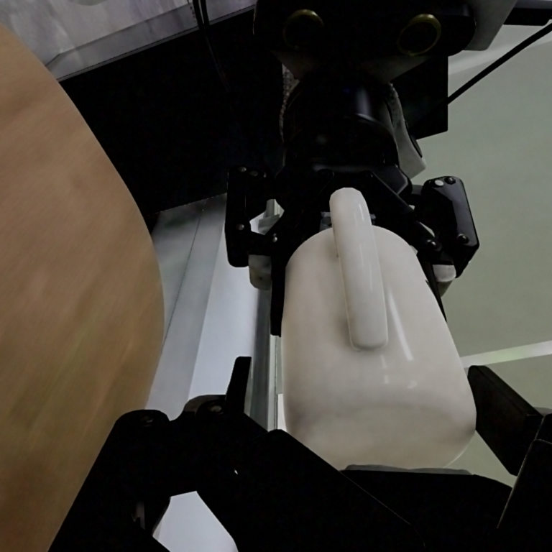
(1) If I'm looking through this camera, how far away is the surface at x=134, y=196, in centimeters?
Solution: 112.3 cm from the camera.
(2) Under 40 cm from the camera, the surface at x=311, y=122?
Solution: yes
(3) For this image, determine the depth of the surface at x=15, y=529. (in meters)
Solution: It's roughly 0.314 m from the lens.
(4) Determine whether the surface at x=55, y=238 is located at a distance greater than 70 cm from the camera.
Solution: no
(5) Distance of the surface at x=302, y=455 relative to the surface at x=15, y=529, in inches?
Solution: My estimate is 13.8 in.
